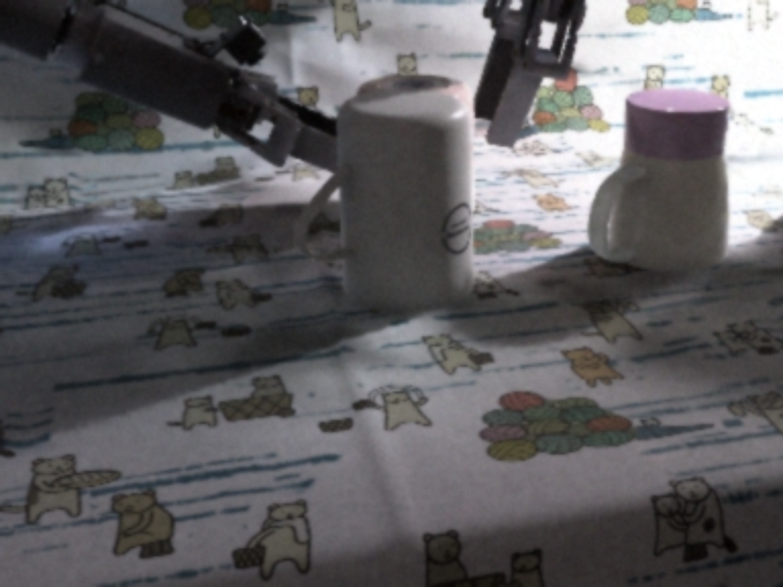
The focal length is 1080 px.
[request] What is the true length of the cream mug @ 667,194, not its size in pixels? In cm, please. Digits only.
[reply] 11.7
[request] Tell me the width of the cream mug @ 667,194 in the real world. In cm, please. Digits only.
[reply] 8.2
[request] I'm curious how wide the white mug @ 423,223 is. In cm, please. Digits only.
[reply] 9.5
